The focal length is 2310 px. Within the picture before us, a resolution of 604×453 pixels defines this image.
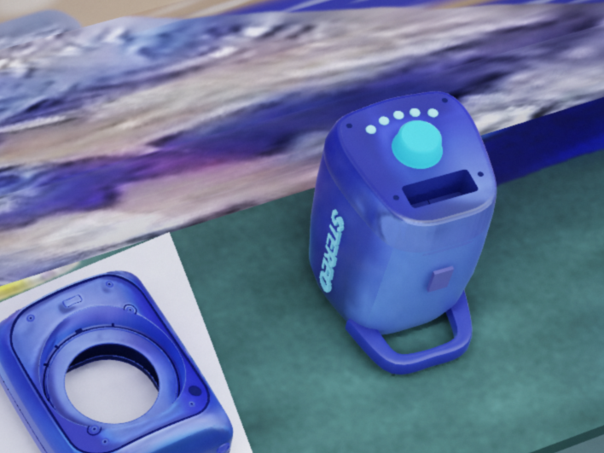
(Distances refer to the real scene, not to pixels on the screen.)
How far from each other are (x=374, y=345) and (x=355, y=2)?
1.181ft

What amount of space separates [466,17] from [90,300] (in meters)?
0.52

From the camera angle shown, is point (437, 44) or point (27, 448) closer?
point (27, 448)

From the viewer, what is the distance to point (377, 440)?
2.39 metres

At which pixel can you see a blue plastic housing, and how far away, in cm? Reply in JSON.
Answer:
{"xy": [85, 309], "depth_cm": 233.2}

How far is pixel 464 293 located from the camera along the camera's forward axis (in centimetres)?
248.3

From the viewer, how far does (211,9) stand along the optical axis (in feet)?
7.49

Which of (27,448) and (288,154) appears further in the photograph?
(288,154)

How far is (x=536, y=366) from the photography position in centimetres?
246.6

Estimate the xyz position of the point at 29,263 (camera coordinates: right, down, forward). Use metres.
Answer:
(-0.294, 0.040, 2.496)

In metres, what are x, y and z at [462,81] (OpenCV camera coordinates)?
(0.180, -0.163, 2.595)

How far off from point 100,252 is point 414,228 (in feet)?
1.41

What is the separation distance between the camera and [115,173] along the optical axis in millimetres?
2433

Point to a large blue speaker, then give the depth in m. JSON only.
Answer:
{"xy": [380, 268], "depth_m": 2.338}

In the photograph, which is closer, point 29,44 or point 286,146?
point 29,44

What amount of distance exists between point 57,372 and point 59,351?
25 millimetres

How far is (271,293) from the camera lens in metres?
2.48

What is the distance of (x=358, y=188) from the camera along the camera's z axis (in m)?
2.30

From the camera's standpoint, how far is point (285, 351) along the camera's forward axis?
2441 millimetres
